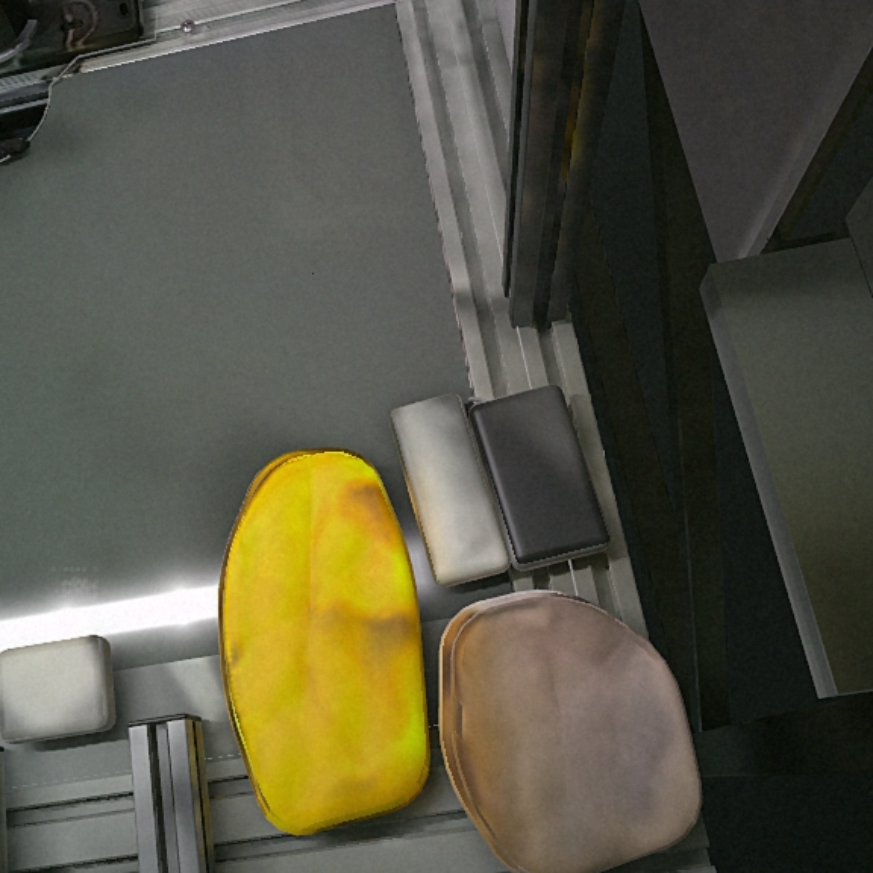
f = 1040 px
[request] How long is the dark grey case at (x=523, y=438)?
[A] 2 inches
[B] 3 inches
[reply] [B]
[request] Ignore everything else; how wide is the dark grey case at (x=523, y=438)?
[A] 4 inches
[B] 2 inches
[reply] [B]
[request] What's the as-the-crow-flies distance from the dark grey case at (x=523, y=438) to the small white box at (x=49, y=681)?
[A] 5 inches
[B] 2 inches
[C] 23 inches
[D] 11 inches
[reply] [D]
